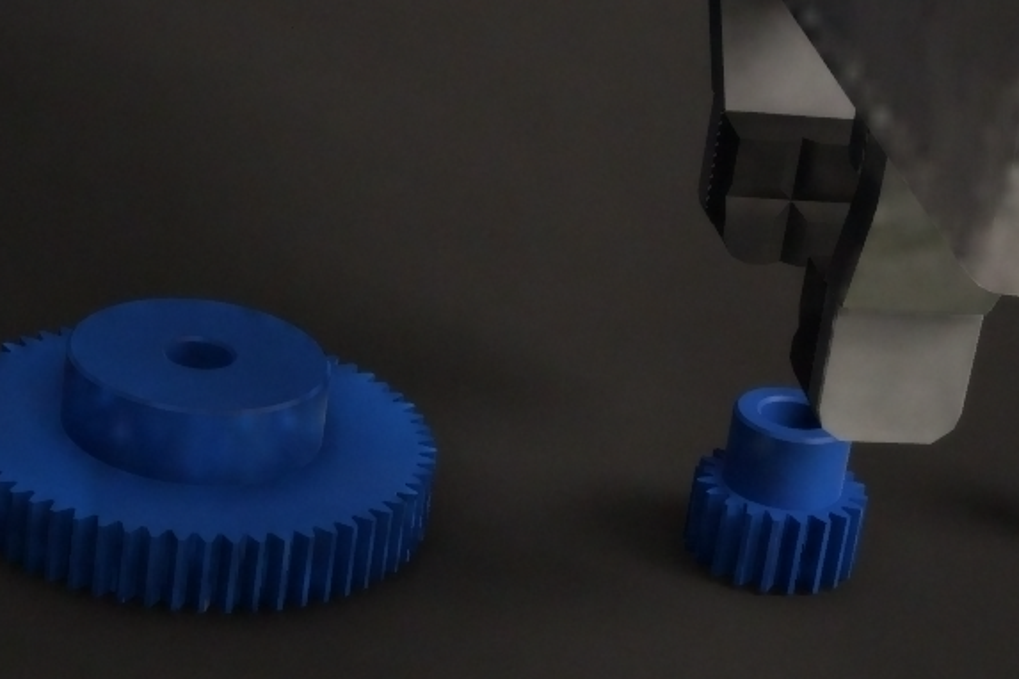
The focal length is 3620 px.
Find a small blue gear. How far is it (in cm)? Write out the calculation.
Location: (783, 535)
Edge pixels: (693, 473), (865, 507)
Apparent size = sqrt((865 - 693)^2 + (507 - 473)^2) = 175 px
True size ≈ 2.3 cm
Distance from the camera = focal length * true size / apparent size = 3620 * 2.3 / 175 = 47.6 cm
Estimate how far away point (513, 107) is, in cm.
60.6
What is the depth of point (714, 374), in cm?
52.0
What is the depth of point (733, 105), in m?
0.471
